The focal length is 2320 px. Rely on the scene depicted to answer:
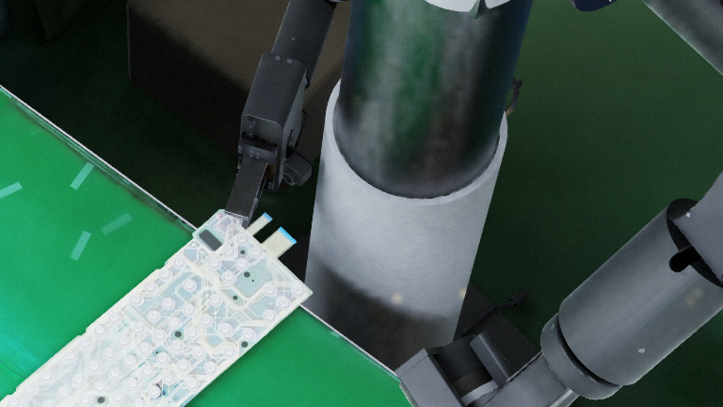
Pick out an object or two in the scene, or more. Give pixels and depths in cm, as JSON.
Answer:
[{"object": "white keypad membrane sheet", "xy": [172, 341], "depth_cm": 220.5}]

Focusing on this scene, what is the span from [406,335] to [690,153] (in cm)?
86.3

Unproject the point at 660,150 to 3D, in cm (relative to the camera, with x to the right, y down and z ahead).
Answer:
(41.6, -7.4, 322.9)

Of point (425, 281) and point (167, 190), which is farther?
point (167, 190)

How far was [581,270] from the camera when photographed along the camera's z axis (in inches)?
123.39

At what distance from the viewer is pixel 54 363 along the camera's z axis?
218.6 centimetres

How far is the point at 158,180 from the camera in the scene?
3.15 metres

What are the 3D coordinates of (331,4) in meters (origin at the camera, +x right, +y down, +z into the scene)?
(-0.030, -0.205, 2.385)

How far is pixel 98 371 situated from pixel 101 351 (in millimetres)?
20

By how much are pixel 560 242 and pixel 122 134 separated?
2.021ft

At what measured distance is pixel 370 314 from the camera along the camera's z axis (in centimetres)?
245.6

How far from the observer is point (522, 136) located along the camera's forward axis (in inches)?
126.92

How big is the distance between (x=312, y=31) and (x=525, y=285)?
0.87m

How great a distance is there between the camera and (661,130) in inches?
127.72

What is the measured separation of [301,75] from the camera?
89.10 inches

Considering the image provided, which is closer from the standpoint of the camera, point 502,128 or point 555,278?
point 502,128

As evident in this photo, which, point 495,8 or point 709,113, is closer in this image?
point 495,8

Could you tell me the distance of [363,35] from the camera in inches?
80.60
